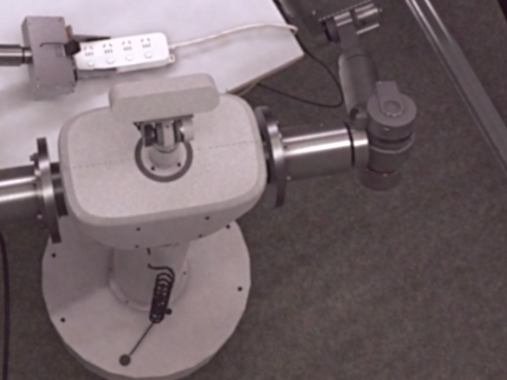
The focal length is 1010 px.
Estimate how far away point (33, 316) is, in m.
2.688
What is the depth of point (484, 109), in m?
3.014
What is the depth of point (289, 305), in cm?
280.0
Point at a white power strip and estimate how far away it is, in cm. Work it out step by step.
Location: (143, 53)
Endpoints: (121, 38), (125, 70)
Span in pixels = sqrt((125 - 121)^2 + (70 - 38)^2) = 32 px
True span: about 7.3 cm
Depth = focal length * true span / span in pixels = 1010 * 7.3 / 32 = 230.4 cm
